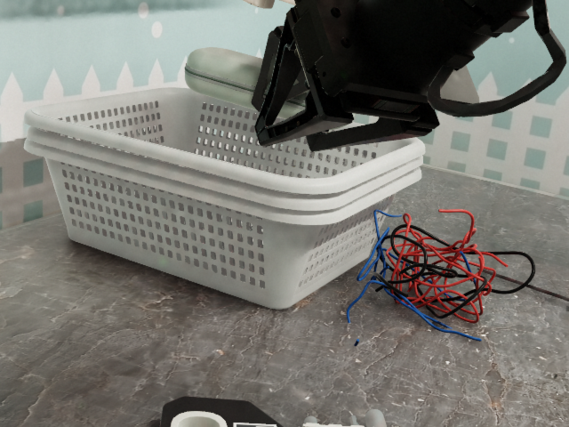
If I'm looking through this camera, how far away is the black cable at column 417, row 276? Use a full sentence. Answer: In camera coordinates, the black cable at column 417, row 276 has a depth of 72.7 cm.
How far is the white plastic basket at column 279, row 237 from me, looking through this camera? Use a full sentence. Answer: The white plastic basket at column 279, row 237 lies at roughly 69.3 cm from the camera.
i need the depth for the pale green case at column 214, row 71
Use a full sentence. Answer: Measured from the camera, the pale green case at column 214, row 71 is 82.1 cm away.
